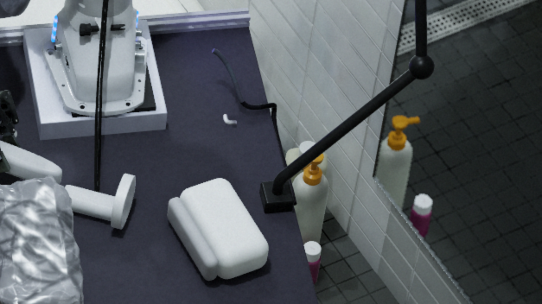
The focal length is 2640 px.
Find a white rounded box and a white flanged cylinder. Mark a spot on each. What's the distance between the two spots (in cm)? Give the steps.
White rounded box: at (207, 208), depth ≈ 439.3 cm
White flanged cylinder: at (125, 193), depth ≈ 437.6 cm
Offset in the image plane ≈ 13.7 cm
Depth offset = 439.3 - 437.6 = 1.7 cm
Total distance = √(offset in the image plane² + depth offset²) = √(13.7² + 1.7²) = 13.8 cm
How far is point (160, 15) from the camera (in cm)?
472.3
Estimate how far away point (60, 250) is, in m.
4.281
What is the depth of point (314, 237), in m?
5.495
